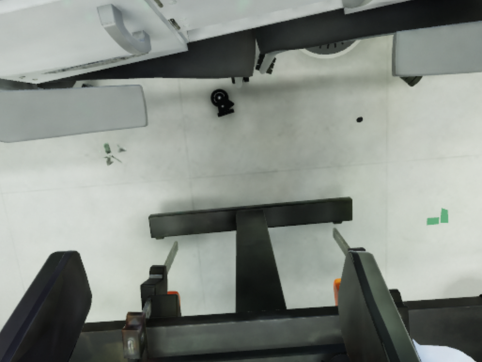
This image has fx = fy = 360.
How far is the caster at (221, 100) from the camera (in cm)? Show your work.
True span ≈ 7.9 cm
Endpoints: (216, 89), (228, 114)
Span in pixels = √((228 - 216)² + (114 - 89)²) = 28 px
Distance = focal length × true span / span in pixels = 360 × 7.9 / 28 = 101.6 cm
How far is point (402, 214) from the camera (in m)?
1.124
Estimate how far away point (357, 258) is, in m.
0.092
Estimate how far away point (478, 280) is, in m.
1.167
